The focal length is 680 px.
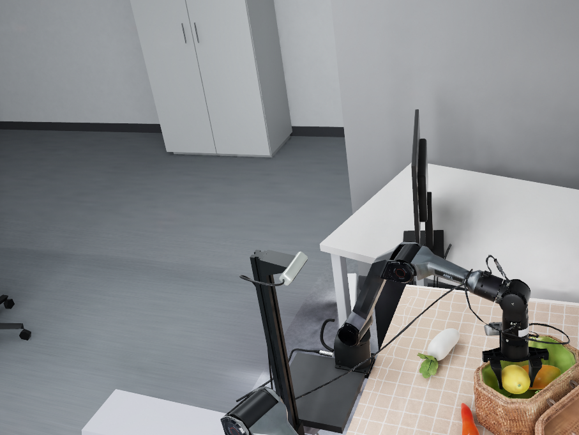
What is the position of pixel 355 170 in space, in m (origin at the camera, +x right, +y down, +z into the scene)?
(0.306, -0.215, 3.122)

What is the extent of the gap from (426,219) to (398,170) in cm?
85.5

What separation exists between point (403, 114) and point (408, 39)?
0.321m

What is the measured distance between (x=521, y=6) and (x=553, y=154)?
609 millimetres

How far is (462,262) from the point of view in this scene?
222.7 centimetres

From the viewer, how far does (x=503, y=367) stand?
165.0 cm

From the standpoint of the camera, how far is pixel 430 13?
8.686 ft

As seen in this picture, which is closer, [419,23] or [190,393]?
[419,23]

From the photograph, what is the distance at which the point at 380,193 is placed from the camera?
272.0cm

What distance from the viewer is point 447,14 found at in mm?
2626

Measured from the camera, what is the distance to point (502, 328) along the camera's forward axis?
1.536m

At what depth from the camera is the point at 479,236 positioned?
2.351 meters

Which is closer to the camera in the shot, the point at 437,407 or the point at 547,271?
the point at 437,407

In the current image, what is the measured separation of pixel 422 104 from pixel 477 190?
45.6 centimetres

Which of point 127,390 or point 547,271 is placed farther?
point 127,390

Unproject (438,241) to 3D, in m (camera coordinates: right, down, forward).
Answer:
(0.514, 0.084, 2.336)

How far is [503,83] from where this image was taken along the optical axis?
2.681 metres
